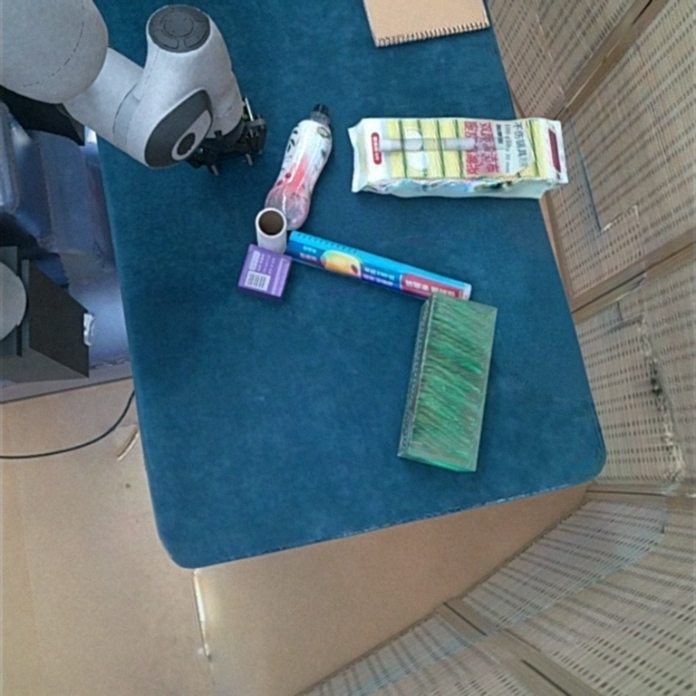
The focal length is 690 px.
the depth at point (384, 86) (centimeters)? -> 118.4 cm
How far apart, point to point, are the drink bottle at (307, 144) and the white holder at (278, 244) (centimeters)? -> 17.0 cm
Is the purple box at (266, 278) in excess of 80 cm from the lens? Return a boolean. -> true
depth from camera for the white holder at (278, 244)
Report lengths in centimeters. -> 104.9 cm
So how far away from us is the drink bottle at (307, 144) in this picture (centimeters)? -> 108.0 cm
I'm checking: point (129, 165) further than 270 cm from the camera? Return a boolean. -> false
